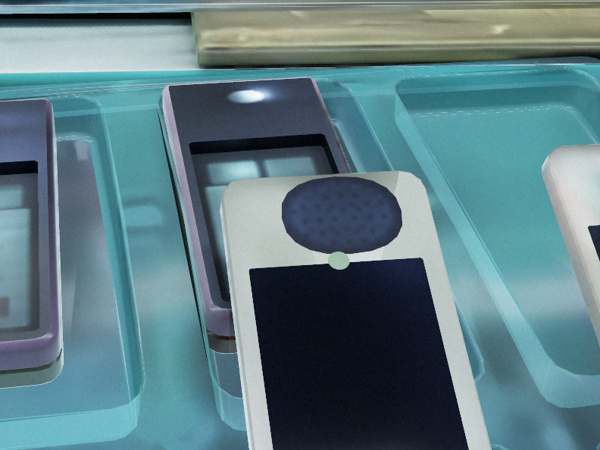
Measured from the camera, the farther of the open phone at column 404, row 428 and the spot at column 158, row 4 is the spot at column 158, row 4.
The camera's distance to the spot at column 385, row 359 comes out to 0.225 metres.
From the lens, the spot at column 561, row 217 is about 0.261 metres away.
